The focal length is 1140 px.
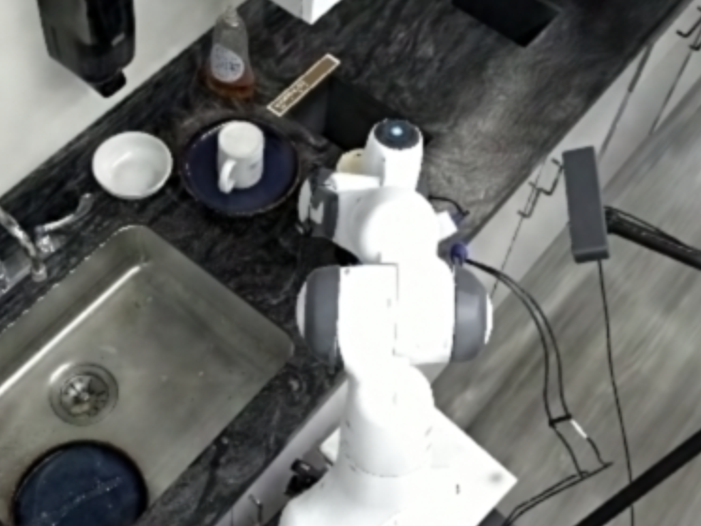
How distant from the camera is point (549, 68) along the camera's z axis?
2291 millimetres

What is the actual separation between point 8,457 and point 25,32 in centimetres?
71.2

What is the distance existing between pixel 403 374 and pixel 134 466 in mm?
779

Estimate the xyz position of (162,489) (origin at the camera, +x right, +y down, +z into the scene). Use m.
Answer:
(-0.312, 0.375, 1.899)

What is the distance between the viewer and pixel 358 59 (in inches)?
88.83

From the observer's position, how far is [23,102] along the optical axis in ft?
5.831

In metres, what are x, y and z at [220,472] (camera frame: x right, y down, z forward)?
(-0.201, 0.324, 1.778)

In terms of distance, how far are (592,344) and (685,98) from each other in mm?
938

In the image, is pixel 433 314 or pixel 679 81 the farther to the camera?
pixel 679 81

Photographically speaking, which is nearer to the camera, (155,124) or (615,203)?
(155,124)

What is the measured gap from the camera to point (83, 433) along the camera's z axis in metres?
1.943

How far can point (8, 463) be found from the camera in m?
1.899

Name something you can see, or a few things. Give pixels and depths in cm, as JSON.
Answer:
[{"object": "white bowl", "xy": [138, 158], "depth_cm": 206.5}]

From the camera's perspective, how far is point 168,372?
2.014m

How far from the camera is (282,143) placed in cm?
210.6

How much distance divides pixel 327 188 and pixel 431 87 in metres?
0.755

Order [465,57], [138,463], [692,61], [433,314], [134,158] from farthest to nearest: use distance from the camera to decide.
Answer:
[692,61] → [465,57] → [134,158] → [138,463] → [433,314]

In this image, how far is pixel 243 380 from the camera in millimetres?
2019
